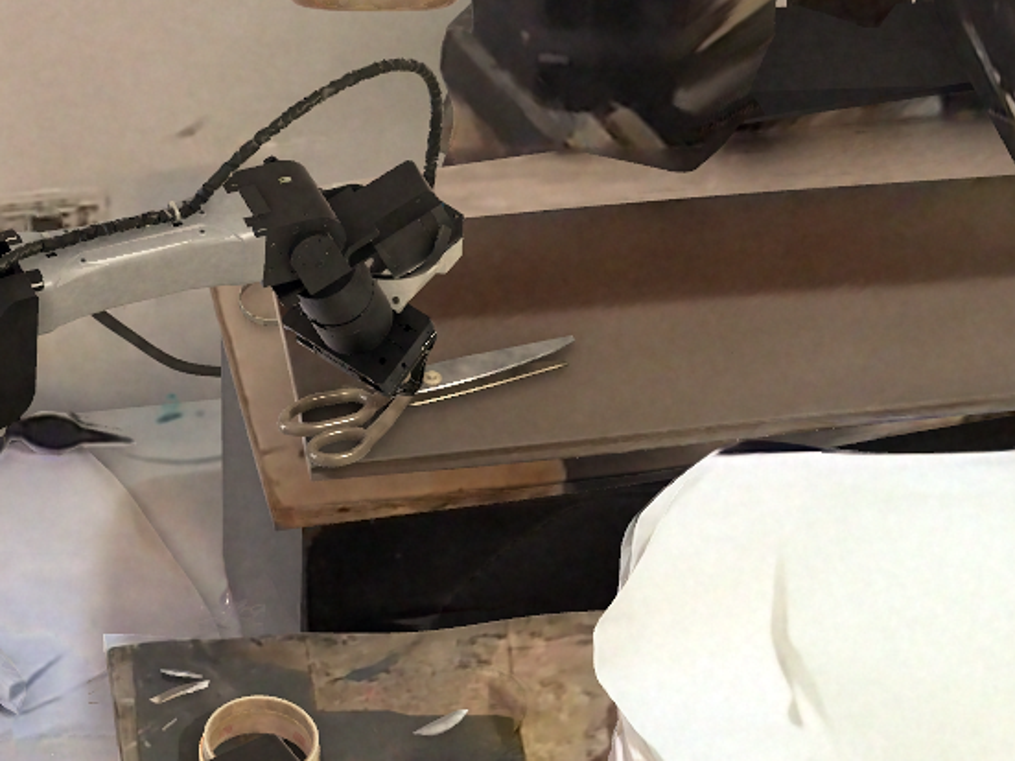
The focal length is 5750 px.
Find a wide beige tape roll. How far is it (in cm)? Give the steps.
Location: (264, 723)
Edges: (215, 728), (307, 733)
Size in pixels = sqrt((307 - 215)**2 + (733 - 728)**2) = 92 px
Actual size ~ 7.0 cm
Distance from the camera = focal length * actual size / size in pixels = 5750 * 7.0 / 92 = 437.5 cm
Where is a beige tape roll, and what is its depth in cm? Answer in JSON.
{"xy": [312, 732], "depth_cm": 434.9}
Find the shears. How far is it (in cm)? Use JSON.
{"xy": [463, 371], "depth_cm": 443.9}
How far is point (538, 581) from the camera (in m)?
4.675
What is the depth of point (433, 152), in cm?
428.7
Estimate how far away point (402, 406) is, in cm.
440.5
